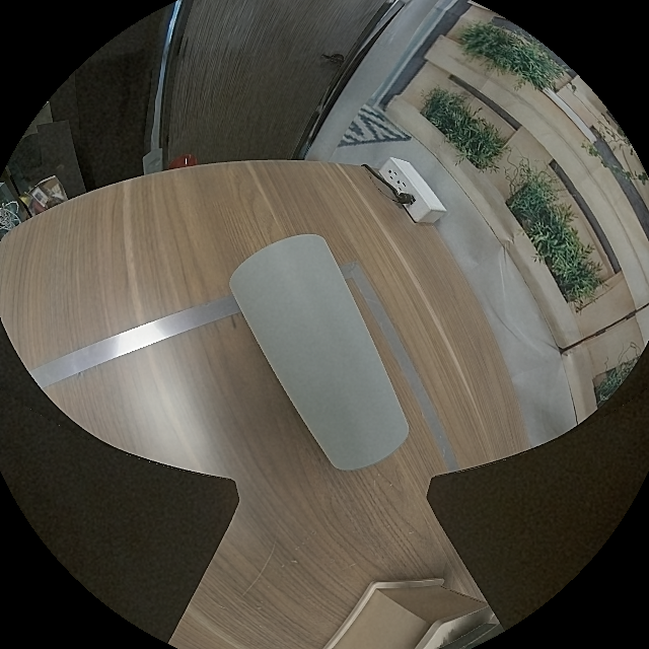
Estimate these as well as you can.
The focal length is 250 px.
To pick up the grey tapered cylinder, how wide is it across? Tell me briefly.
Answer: Around 0.07 m, I'd say.
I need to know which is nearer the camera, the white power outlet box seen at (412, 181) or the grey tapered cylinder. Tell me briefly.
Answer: The grey tapered cylinder is closest.
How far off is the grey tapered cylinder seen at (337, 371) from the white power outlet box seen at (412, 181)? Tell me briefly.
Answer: Around 0.40 m, point to point.
